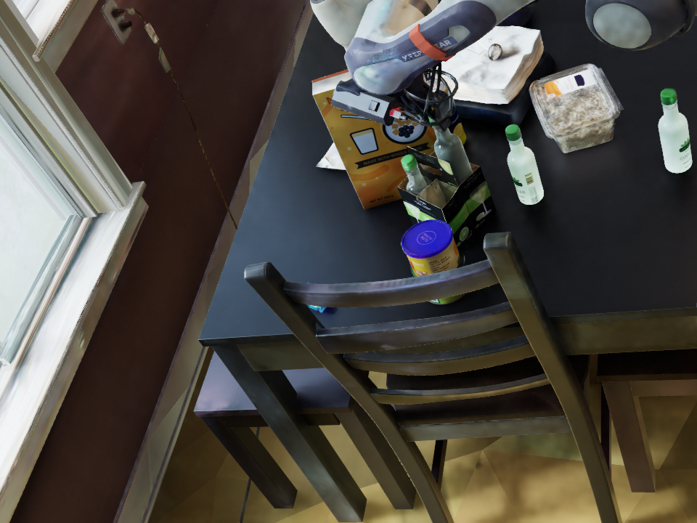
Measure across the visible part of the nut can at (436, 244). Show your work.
Physical size: about 8.5 cm
Endpoints: (406, 254), (454, 240)
Size in pixels = sqrt((454 - 406)^2 + (254 - 240)^2) = 50 px
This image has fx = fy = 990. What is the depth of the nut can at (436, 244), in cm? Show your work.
Depth = focal length * physical size / size in pixels = 990 * 8.5 / 50 = 168.3 cm
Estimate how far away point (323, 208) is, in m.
1.983
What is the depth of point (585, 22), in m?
2.125
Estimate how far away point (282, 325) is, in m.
1.799
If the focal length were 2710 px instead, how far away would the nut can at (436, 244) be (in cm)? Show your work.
Depth = focal length * physical size / size in pixels = 2710 * 8.5 / 50 = 460.7 cm
